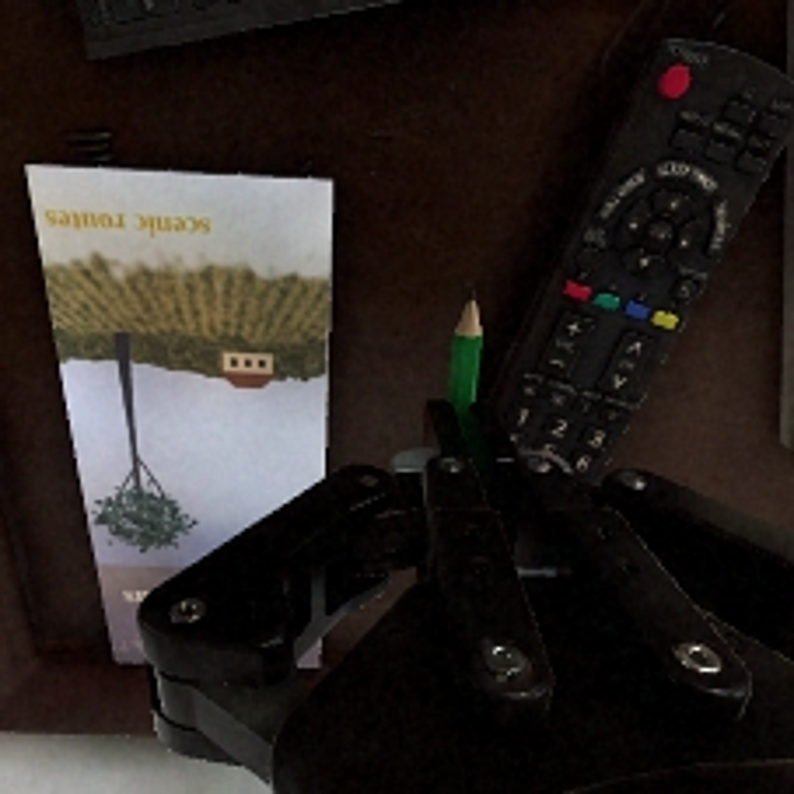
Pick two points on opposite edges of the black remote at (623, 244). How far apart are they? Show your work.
Actual span ≈ 5.0 cm
Edge pixels: (573, 217), (702, 288)
Span in pixels = √((702 - 573)² + (288 - 217)²) = 147 px
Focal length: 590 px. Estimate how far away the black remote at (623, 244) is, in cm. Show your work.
Distance = focal length × actual span / span in pixels = 590 × 5.0 / 147 = 20.1 cm
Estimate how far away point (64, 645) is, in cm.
29.4
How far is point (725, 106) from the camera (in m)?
0.17
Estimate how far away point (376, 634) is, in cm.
8.7
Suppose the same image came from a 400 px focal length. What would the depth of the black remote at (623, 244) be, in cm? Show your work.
Distance = focal length × actual span / span in pixels = 400 × 5.0 / 147 = 13.6 cm
